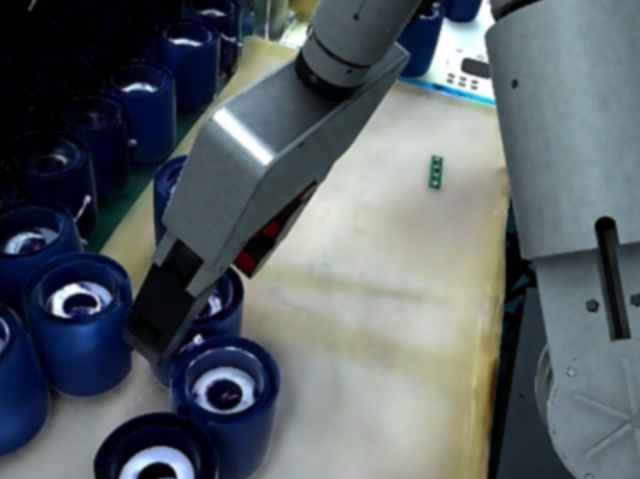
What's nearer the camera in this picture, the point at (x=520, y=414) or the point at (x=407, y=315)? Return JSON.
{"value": "point at (x=407, y=315)"}
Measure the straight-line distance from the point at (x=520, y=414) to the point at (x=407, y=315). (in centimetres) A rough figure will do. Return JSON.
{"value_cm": 43}
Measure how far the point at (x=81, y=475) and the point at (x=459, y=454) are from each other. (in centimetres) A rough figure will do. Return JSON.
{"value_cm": 35}
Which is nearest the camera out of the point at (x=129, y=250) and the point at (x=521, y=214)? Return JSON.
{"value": "point at (x=521, y=214)"}
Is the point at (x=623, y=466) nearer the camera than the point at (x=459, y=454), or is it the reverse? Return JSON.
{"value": "point at (x=623, y=466)"}
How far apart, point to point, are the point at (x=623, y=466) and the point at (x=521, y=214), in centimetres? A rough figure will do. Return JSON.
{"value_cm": 12}
